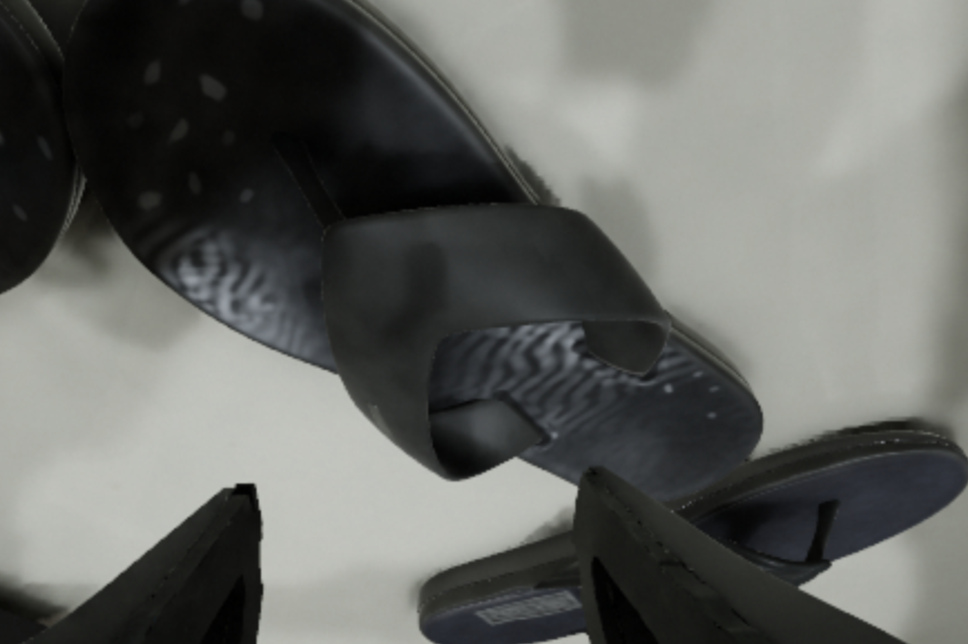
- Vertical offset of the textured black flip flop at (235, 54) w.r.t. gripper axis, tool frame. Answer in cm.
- up by 6.0 centimeters
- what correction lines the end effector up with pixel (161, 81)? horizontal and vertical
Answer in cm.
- left by 5.5 centimeters; up by 5.4 centimeters
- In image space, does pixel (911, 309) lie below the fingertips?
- no
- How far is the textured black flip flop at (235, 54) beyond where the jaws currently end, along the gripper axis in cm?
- 7.7 centimeters
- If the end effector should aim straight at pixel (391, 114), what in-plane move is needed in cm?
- left by 0.4 centimeters; up by 4.6 centimeters
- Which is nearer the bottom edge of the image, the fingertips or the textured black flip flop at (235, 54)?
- the fingertips
